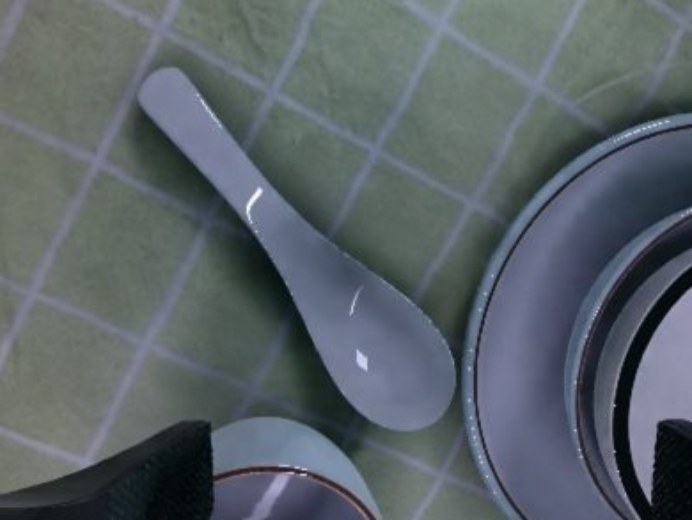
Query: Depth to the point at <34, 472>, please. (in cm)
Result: Roughly 26.4 centimeters.
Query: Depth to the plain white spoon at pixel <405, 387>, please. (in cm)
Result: Roughly 25.2 centimeters.
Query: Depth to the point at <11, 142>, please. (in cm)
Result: Roughly 24.7 centimeters.
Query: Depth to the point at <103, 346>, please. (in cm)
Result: Roughly 25.9 centimeters.
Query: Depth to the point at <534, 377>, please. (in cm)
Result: Roughly 26.9 centimeters.
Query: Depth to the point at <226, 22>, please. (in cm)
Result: Roughly 24.7 centimeters.
